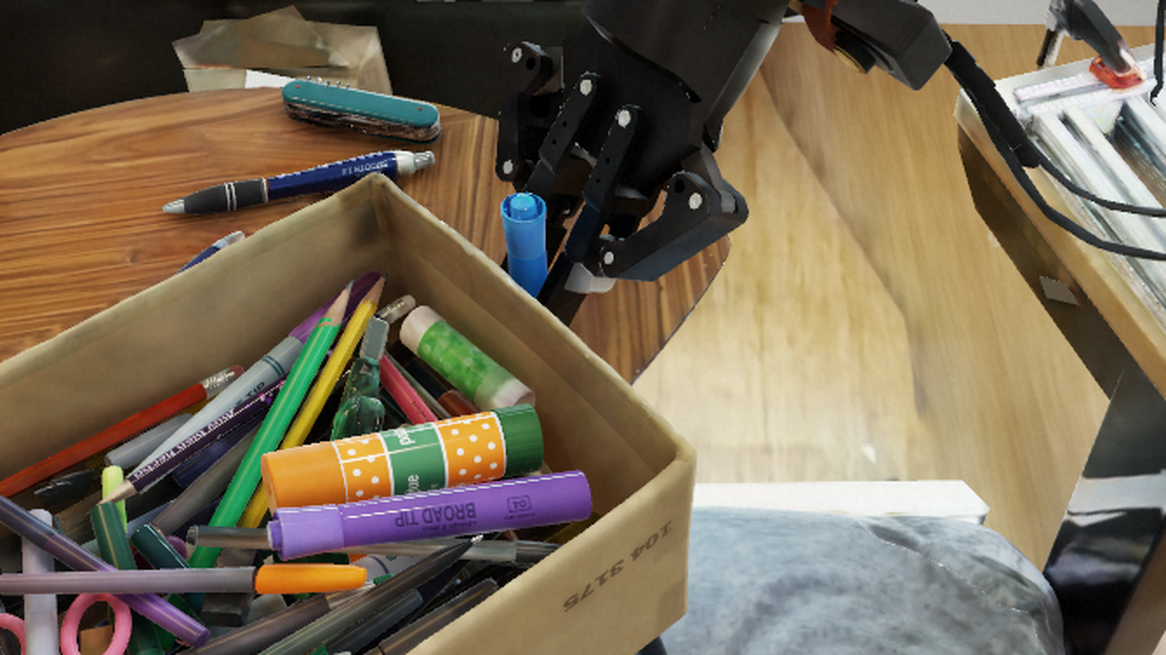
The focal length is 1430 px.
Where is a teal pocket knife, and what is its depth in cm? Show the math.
Location: (322, 112)
Edges: (281, 95), (439, 124)
Span in the image = √((439 - 281)² + (124 - 95)²) = 161 px
Physical span ≈ 8.9 cm
Depth = focal length × physical span / span in the image = 1430 × 8.9 / 161 = 79.0 cm
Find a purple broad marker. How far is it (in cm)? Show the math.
Location: (574, 492)
Edges: (342, 529), (590, 493)
Span in the image = √((590 - 342)² + (529 - 493)²) = 251 px
Physical span ≈ 9.3 cm
Depth = focal length × physical span / span in the image = 1430 × 9.3 / 251 = 53.0 cm
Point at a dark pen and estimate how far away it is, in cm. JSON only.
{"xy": [322, 631], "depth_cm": 50.1}
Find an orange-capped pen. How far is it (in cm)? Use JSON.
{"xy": [141, 579], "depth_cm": 50.0}
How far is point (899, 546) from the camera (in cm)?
121.8
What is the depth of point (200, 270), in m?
0.57
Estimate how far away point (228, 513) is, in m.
0.55
